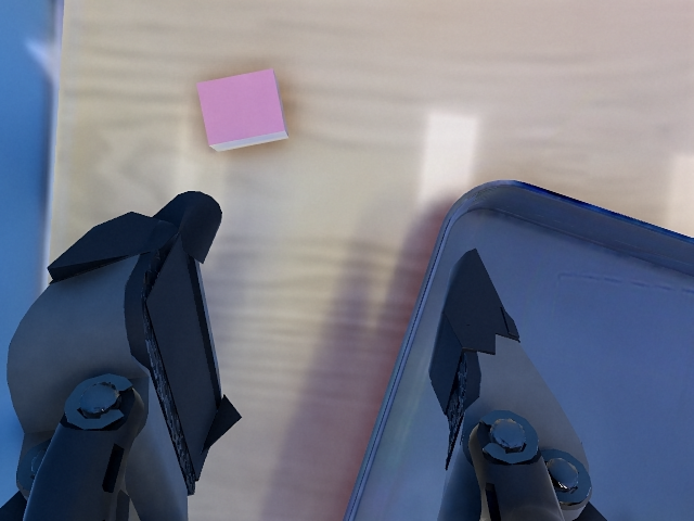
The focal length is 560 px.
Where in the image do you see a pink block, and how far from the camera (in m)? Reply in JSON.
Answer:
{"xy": [238, 113], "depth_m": 0.210}

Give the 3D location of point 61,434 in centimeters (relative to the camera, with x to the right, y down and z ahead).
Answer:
(-3.6, 2.2, 7.0)

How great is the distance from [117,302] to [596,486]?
0.220 m

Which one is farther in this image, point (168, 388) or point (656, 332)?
point (656, 332)

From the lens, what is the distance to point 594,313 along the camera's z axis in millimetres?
227

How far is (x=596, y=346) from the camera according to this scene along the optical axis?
22.8 cm

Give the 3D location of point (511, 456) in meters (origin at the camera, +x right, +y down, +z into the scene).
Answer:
(0.023, 0.028, 0.079)

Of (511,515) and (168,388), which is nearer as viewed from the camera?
(511,515)

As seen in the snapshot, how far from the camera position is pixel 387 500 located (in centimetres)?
23.0

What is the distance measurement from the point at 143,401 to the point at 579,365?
194 millimetres

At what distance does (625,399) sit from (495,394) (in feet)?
0.534

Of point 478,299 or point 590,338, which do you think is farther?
point 590,338

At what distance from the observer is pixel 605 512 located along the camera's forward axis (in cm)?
23.1

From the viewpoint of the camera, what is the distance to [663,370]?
0.228 metres

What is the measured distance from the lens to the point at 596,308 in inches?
8.94

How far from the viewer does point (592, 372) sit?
0.228m

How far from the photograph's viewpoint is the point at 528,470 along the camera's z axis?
76 millimetres

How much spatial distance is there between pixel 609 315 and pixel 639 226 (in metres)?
0.053
